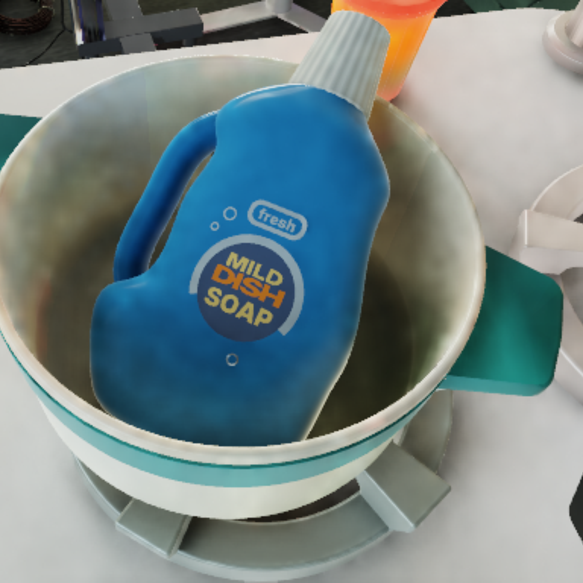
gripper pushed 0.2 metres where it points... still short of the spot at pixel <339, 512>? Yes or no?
no
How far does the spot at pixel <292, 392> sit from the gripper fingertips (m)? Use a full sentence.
Distance from the claw tips to the spot at pixel <292, 392> is estimated at 0.091 metres.
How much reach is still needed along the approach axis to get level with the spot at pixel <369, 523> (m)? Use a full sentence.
Counting only the direction the gripper points, the spot at pixel <369, 523> is ahead of the jaw tips by 0.080 metres.
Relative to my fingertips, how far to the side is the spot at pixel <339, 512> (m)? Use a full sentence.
The off-center distance of the spot at pixel <339, 512> from the gripper centerline is 0.033 metres right.
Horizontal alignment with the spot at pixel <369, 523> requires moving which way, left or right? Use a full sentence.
The side of the gripper that the spot at pixel <369, 523> is on is the right.
